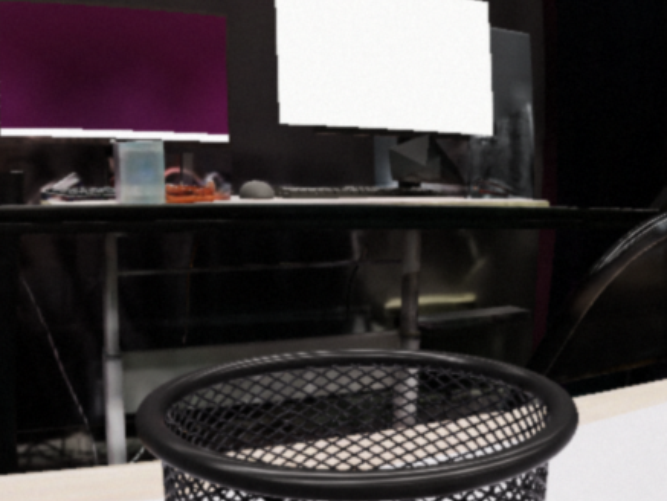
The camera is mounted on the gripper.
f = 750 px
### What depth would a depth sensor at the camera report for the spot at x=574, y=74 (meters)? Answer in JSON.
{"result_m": 1.52}

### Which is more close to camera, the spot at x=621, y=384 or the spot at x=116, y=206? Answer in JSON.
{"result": "spot at x=116, y=206"}

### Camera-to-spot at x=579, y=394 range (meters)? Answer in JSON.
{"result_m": 1.56}

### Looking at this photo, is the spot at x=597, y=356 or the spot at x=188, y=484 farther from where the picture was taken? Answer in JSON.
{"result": "spot at x=597, y=356"}

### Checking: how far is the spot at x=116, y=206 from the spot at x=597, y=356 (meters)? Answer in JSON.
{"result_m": 0.65}

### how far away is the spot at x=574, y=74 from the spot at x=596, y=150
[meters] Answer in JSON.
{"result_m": 0.17}

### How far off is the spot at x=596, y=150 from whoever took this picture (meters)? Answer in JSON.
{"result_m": 1.53}

